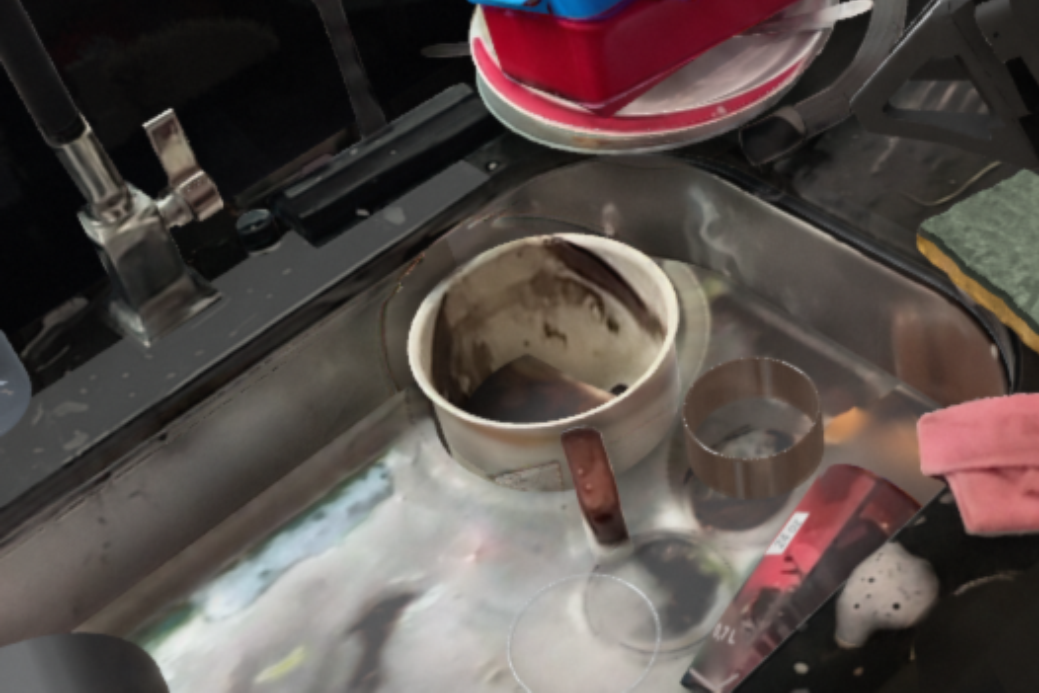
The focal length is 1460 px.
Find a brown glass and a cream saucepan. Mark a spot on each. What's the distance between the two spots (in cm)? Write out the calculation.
Brown glass: pixel (797, 382), depth ≈ 82.3 cm
Cream saucepan: pixel (629, 301), depth ≈ 89.0 cm
Difference in the image plane ≈ 10.6 cm
Depth difference = 89.0 - 82.3 = 6.7 cm
Total distance = sqrt(difference in the image plane^2 + depth difference^2) = sqrt(10.6^2 + 6.7^2) = 12.5 cm
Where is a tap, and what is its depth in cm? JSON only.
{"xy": [135, 273], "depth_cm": 78.3}
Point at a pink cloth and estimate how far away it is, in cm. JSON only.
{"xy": [1002, 482], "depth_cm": 65.3}
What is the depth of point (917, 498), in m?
0.784
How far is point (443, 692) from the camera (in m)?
0.738
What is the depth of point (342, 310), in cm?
83.5
